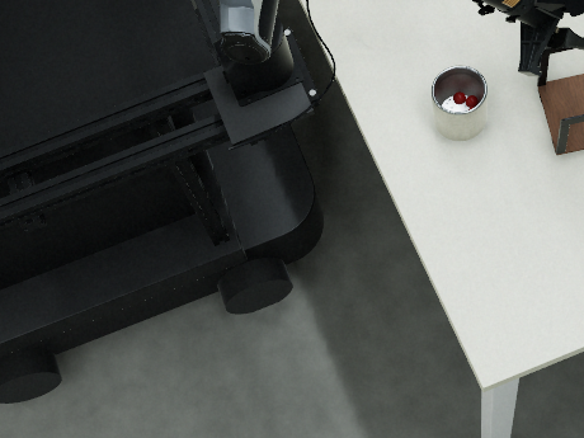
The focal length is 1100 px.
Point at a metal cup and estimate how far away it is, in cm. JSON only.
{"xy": [457, 117], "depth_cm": 139.5}
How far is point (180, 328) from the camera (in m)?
2.237
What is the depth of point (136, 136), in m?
1.803
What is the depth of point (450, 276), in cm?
140.2
